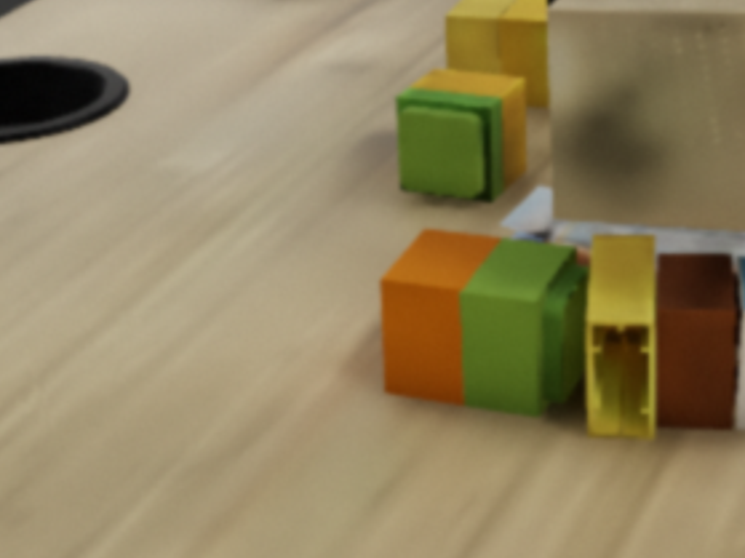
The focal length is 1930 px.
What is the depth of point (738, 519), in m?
0.426
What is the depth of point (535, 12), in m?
0.668
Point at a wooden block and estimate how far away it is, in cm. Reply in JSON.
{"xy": [735, 102], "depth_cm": 41.8}
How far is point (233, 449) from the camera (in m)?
0.470
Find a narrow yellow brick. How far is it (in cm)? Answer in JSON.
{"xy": [634, 345], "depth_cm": 50.1}
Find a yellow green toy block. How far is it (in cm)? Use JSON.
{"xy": [455, 132], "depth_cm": 58.8}
